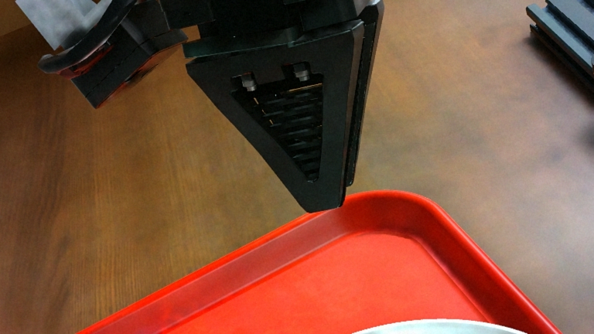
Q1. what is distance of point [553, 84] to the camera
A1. 577 mm.

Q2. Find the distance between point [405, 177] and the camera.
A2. 554 mm.

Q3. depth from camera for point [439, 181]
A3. 541 mm.

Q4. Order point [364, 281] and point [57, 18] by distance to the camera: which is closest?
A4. Point [57, 18].

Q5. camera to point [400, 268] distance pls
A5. 492 mm.

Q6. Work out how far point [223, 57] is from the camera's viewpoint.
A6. 371 mm.

